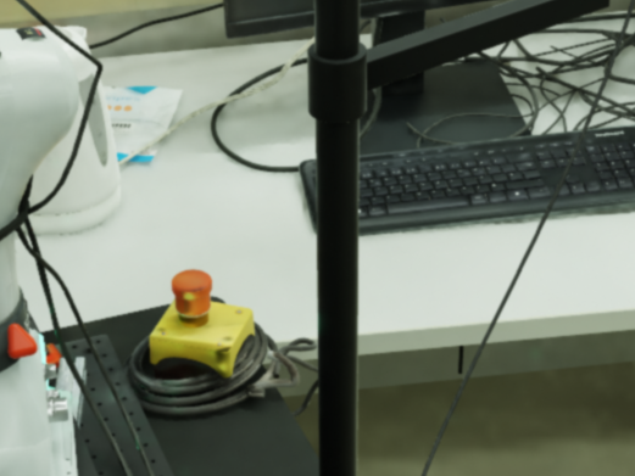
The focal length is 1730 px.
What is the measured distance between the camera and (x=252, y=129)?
2.380 meters

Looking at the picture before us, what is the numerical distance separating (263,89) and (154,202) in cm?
28.2

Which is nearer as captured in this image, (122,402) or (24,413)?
(24,413)

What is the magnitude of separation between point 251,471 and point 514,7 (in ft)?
1.684

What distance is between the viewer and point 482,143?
2.280 meters

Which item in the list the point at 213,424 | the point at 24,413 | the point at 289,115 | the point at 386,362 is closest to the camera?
the point at 24,413

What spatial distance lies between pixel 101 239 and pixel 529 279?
0.526 m

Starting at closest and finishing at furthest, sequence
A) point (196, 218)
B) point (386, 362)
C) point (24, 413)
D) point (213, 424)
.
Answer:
point (24, 413) → point (213, 424) → point (196, 218) → point (386, 362)

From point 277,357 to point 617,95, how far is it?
925mm

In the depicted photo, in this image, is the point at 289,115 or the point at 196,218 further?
the point at 289,115

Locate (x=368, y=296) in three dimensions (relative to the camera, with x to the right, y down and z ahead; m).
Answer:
(0.059, 0.068, 2.038)

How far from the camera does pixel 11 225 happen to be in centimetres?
144.4

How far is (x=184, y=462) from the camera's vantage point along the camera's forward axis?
1627mm

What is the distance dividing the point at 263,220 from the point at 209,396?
20.92 inches

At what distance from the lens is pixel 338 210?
134.4 centimetres

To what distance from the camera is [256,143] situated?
2.349m

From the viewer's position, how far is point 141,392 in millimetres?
1687

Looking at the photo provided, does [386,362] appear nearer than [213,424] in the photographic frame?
No

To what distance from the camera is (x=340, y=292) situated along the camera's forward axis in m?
1.386

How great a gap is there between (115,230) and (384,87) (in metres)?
0.474

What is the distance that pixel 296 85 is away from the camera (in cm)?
248.6

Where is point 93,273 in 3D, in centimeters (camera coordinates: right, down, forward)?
(-27.1, 4.3, 208.6)

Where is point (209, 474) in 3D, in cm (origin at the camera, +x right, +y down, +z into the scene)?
(-10.1, 22.1, 161.3)
